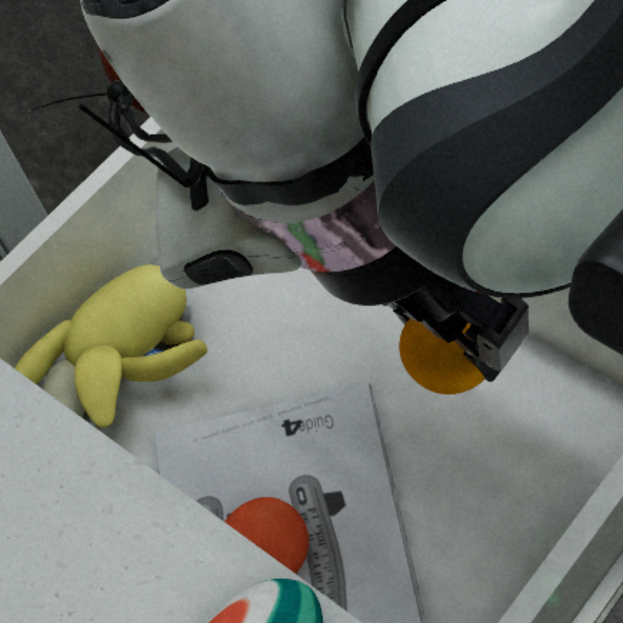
**Question:** closest to cam between pixel column 476, row 215 and the yellow toy located at column 129, row 300?
**Answer:** pixel column 476, row 215

**Question:** closest to cam between pixel column 80, row 465 and pixel column 232, row 153?
**Answer:** pixel column 232, row 153

**Question:** closest to cam between pixel column 290, row 26 and pixel column 517, row 23?
**Answer:** pixel column 517, row 23

**Question:** How far is pixel column 400, row 47 from where the picture was taken, in inches? Digits only.
**Answer:** 16.0

**Question:** pixel column 466, row 187 further than 10 inches from cam
**Answer:** Yes

